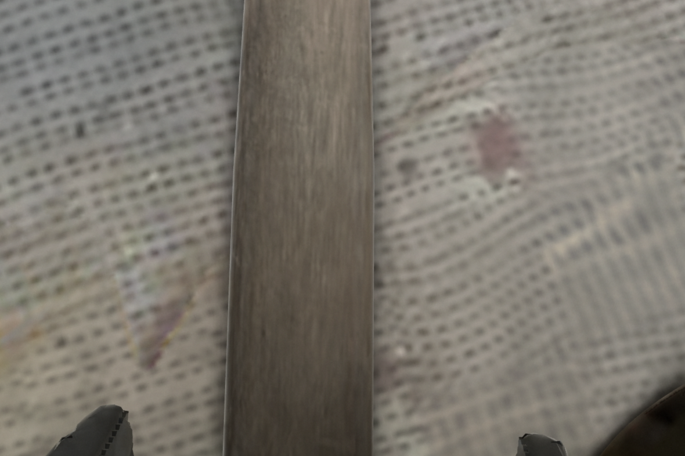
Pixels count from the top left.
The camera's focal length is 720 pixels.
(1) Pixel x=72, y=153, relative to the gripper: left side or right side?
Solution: Left.
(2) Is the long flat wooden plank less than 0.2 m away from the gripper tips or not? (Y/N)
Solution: Y.
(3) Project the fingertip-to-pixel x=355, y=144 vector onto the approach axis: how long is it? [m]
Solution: 0.079 m.
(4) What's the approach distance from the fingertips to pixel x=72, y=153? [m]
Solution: 0.087 m.
